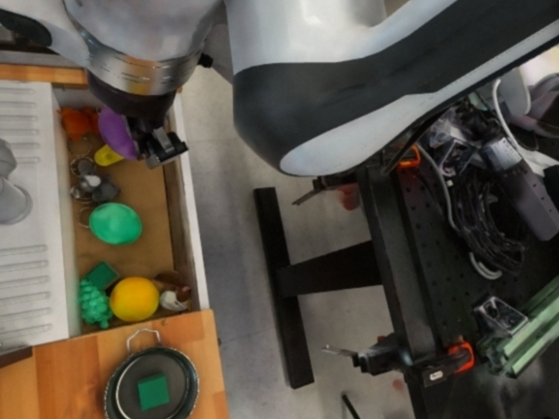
the dark pot @ (126,402)-to-green block @ (102,272) depth gap (mm): 94
the green rounded toy @ (118,228)-to-spot at pixel (278,323) depth gap (mm): 585
Distance (the orange plush toy @ (73,121), the grey plush toy @ (91,184)) (mm): 96
line length the spot at pixel (413,178) to the spot at pixel (278,323) (mm): 756
the brown white plush toy @ (165,280) observed depth (mm): 524
the spot at pixel (365,38) or the yellow rounded toy @ (137,306) nearer camera: spot at pixel (365,38)
the grey plush toy @ (91,184) camera range (mm): 528
depth to the orange plush toy @ (73,121) (mm): 541
